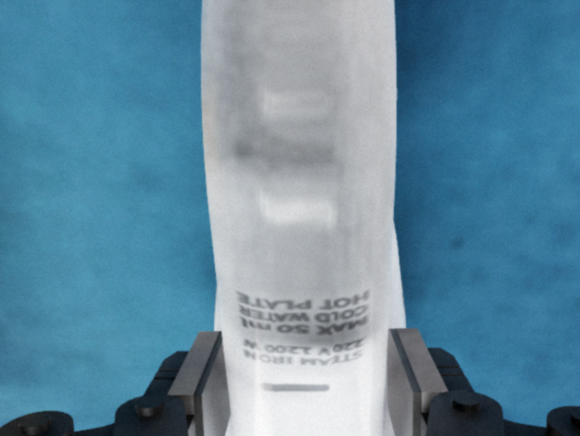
The camera is separated from the spot at [381, 43] by 80 millimetres.
The depth of the spot at [41, 214] is 221 millimetres.
Looking through the camera, the spot at [485, 292] is about 239 millimetres away.
